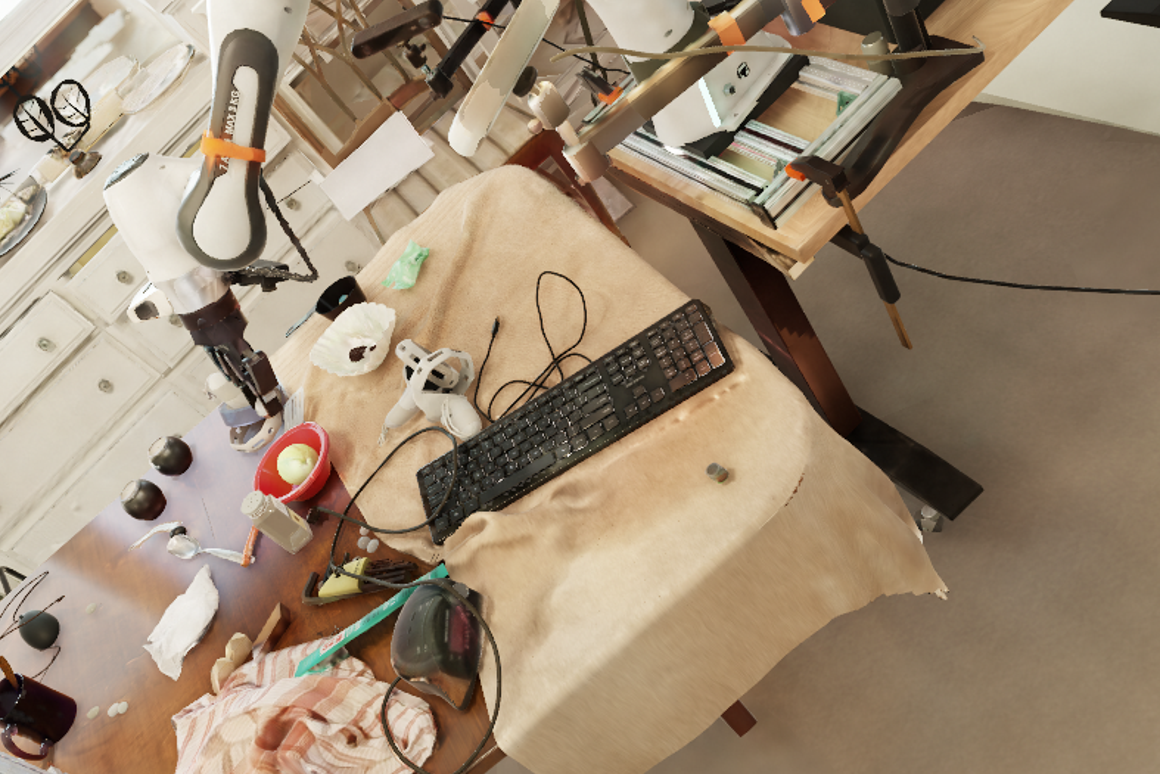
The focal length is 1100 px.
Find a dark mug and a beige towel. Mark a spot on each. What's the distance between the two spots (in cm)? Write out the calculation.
Dark mug: at (55, 714), depth ≈ 164.0 cm
Beige towel: at (641, 537), depth ≈ 127.4 cm
Offset in the image plane ≈ 89.9 cm
Depth offset = 164.0 - 127.4 = 36.6 cm
Total distance = √(offset in the image plane² + depth offset²) = √(89.9² + 36.6²) = 97.1 cm
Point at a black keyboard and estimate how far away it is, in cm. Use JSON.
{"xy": [557, 447], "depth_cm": 140.8}
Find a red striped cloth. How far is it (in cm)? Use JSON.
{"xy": [325, 734], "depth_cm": 130.3}
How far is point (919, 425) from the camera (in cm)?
212.4
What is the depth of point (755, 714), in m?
1.969
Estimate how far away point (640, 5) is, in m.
1.439
